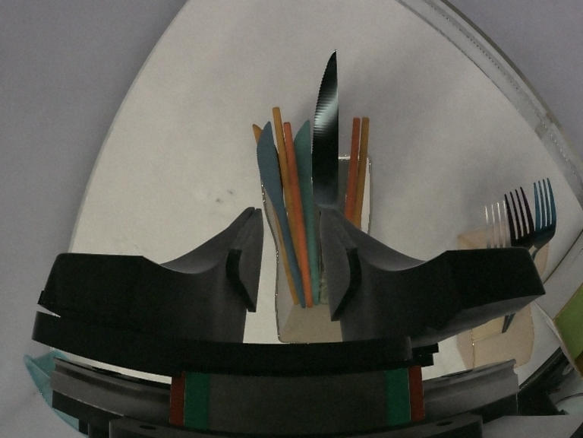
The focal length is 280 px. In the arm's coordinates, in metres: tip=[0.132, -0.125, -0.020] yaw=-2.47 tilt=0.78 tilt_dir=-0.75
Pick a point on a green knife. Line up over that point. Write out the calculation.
Green knife: at (306, 159)
Where the gripper would land: (304, 188)
Offset right in the picture ≈ 0.002 m
Offset up in the picture ≈ 0.022 m
Picture right, in the arm's axes = (cos(yaw), sin(yaw)) = (cos(-2.47), sin(-2.47)) = (-0.783, -0.622)
Picture up, in the arm's axes = (-sin(yaw), cos(yaw)) = (0.622, -0.783)
Move = offset right * picture right + offset up * picture up = 0.002 * (-0.783, -0.622) + 0.022 * (0.622, -0.783) = (0.012, -0.018) m
Target = tip + move = (0.132, -0.125) + (0.012, -0.018) = (0.144, -0.143) m
Distance to move = sqrt(0.012^2 + (-0.018)^2) = 0.022 m
Lined up to begin with (within 0.02 m)? 0.022 >= 0.02, so no
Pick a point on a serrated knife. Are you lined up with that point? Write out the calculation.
Serrated knife: at (326, 129)
Where the gripper would land: (304, 188)
Offset right in the picture ≈ 0.017 m
Offset up in the picture ≈ 0.042 m
Picture right, in the arm's axes = (cos(yaw), sin(yaw)) = (cos(-2.47), sin(-2.47)) = (-0.783, -0.622)
Picture up, in the arm's axes = (-sin(yaw), cos(yaw)) = (0.622, -0.783)
Move = offset right * picture right + offset up * picture up = 0.017 * (-0.783, -0.622) + 0.042 * (0.622, -0.783) = (0.013, -0.043) m
Target = tip + move = (0.132, -0.125) + (0.013, -0.043) = (0.145, -0.168) m
Distance to move = sqrt(0.013^2 + (-0.043)^2) = 0.045 m
Lined up (within 0.02 m)? 0.045 >= 0.02, so no
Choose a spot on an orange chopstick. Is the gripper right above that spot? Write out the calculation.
Orange chopstick: at (356, 130)
Where the gripper would land: (304, 188)
Offset right in the picture ≈ 0.036 m
Offset up in the picture ≈ 0.042 m
Picture right, in the arm's axes = (cos(yaw), sin(yaw)) = (cos(-2.47), sin(-2.47)) = (-0.783, -0.622)
Picture up, in the arm's axes = (-sin(yaw), cos(yaw)) = (0.622, -0.783)
Move = offset right * picture right + offset up * picture up = 0.036 * (-0.783, -0.622) + 0.042 * (0.622, -0.783) = (-0.002, -0.055) m
Target = tip + move = (0.132, -0.125) + (-0.002, -0.055) = (0.130, -0.180) m
Distance to move = sqrt((-0.002)^2 + (-0.055)^2) = 0.055 m
Lined up (within 0.02 m)? 0.055 >= 0.02, so no
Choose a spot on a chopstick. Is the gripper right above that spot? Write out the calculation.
Chopstick: at (363, 163)
Where the gripper would land: (304, 188)
Offset right in the picture ≈ 0.043 m
Offset up in the picture ≈ 0.020 m
Picture right, in the arm's axes = (cos(yaw), sin(yaw)) = (cos(-2.47), sin(-2.47)) = (-0.783, -0.622)
Picture up, in the arm's axes = (-sin(yaw), cos(yaw)) = (0.622, -0.783)
Move = offset right * picture right + offset up * picture up = 0.043 * (-0.783, -0.622) + 0.020 * (0.622, -0.783) = (-0.021, -0.042) m
Target = tip + move = (0.132, -0.125) + (-0.021, -0.042) = (0.111, -0.167) m
Distance to move = sqrt((-0.021)^2 + (-0.042)^2) = 0.047 m
Lined up (within 0.02 m)? 0.047 >= 0.02, so no
